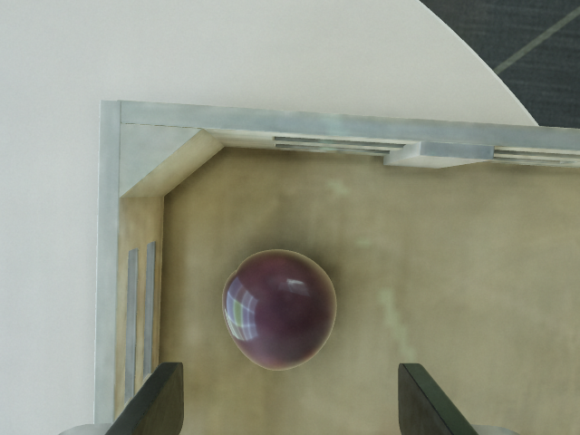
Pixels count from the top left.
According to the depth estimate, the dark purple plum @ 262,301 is 14.0 centimeters from the camera.
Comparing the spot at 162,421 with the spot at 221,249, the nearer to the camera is the spot at 162,421.
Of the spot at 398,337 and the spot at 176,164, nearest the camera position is the spot at 176,164.
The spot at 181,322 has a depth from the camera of 19.0 centimeters.
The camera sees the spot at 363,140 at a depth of 13.9 centimeters.
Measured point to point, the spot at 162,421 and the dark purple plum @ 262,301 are 5.8 centimeters apart.
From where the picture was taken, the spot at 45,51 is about 18.3 centimeters away.
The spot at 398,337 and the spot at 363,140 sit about 11.7 centimeters from each other.
